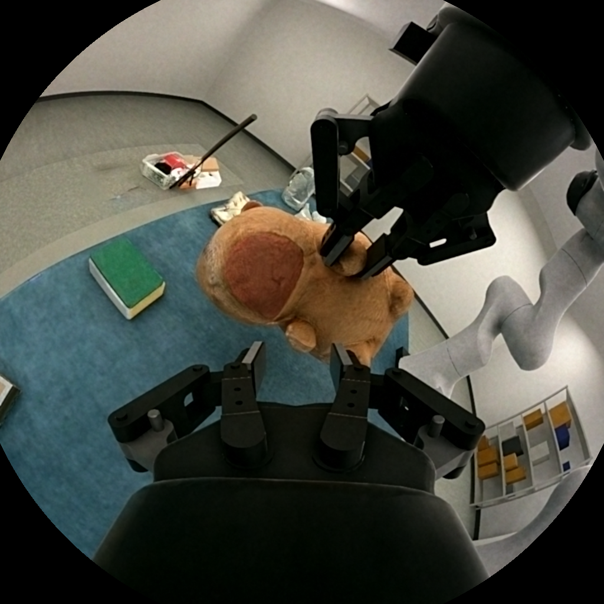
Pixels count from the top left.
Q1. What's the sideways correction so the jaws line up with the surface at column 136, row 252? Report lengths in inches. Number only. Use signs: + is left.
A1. +9

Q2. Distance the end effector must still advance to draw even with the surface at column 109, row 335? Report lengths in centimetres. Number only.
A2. 6

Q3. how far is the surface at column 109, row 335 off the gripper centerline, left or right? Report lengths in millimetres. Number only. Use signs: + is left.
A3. +232

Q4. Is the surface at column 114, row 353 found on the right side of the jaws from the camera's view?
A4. No

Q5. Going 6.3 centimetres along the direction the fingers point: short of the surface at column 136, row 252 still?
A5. Yes

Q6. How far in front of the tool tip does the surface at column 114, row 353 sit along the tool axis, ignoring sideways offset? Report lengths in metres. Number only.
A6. 0.05

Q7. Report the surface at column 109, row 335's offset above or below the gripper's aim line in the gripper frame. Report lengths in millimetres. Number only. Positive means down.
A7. +14

